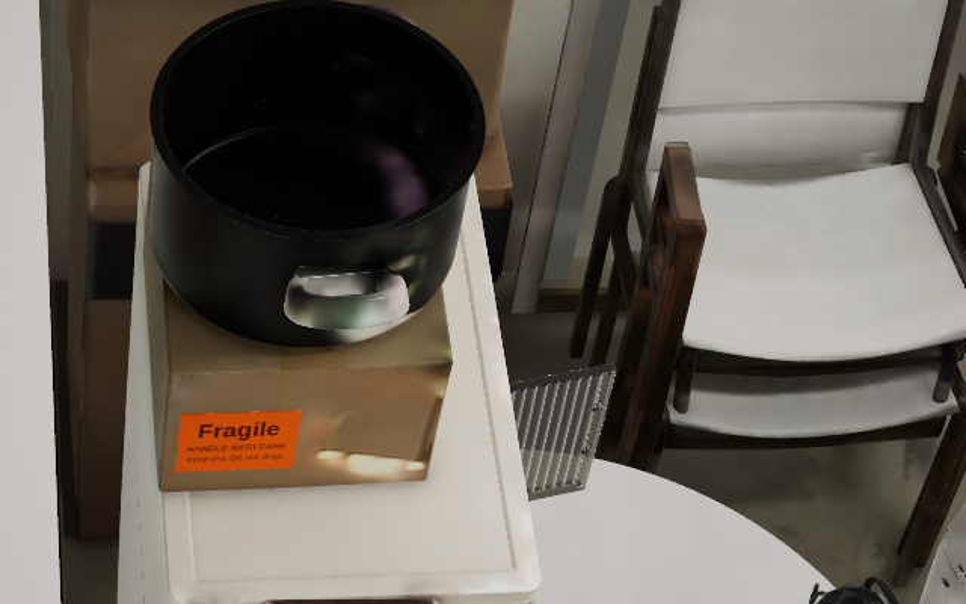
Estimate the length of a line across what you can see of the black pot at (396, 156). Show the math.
Real span ≈ 24.2 cm
Edges: (152, 174), (472, 174)
Span in the image = 472 - 152 = 320 px
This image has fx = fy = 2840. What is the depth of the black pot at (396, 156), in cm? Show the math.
Depth = focal length * real span / span in the image = 2840 * 24.2 / 320 = 214.8 cm
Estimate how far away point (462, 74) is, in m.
2.218
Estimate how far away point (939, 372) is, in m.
3.891
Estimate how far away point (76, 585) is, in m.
4.062
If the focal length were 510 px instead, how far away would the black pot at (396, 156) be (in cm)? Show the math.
Depth = focal length * real span / span in the image = 510 * 24.2 / 320 = 38.6 cm
